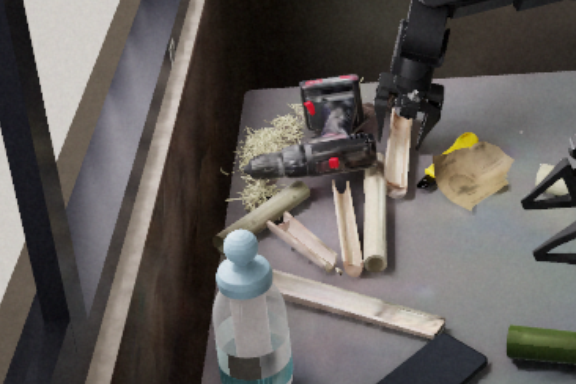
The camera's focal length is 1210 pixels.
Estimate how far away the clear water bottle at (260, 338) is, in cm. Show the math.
Physical size ≈ 8.5 cm
Endpoints: (215, 344), (289, 335)
Apparent size = √((289 − 215)² + (344 − 335)²) = 75 px
Distance from the camera = focal length × physical size / apparent size = 1210 × 8.5 / 75 = 137.1 cm
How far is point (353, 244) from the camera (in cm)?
167.7
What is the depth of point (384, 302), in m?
1.542
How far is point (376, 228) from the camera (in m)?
1.667
